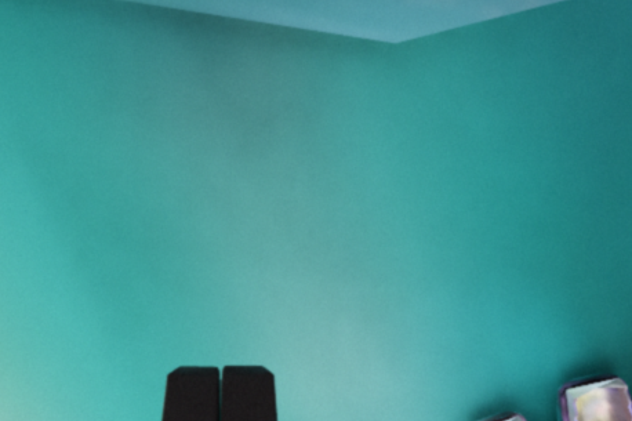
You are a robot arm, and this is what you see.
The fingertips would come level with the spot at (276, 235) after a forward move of 105mm.
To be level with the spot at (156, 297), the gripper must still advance 96mm.
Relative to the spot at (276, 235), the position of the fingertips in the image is lower.
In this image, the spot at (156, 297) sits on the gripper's left.
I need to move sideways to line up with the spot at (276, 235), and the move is 14mm right.
